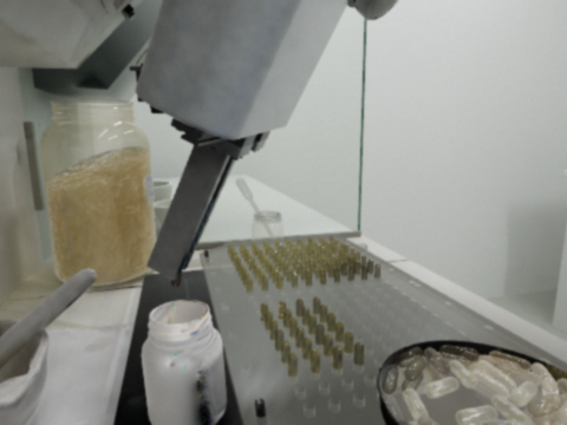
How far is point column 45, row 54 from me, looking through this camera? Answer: 41cm.
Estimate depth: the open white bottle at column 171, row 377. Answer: 23cm.
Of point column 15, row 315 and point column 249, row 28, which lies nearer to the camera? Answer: Point column 249, row 28.
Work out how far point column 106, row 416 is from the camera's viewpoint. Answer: 28cm.
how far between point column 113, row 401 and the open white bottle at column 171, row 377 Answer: 11cm.
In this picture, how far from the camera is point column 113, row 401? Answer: 30cm.
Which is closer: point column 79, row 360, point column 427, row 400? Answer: Point column 427, row 400.
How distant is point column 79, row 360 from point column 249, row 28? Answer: 35cm.
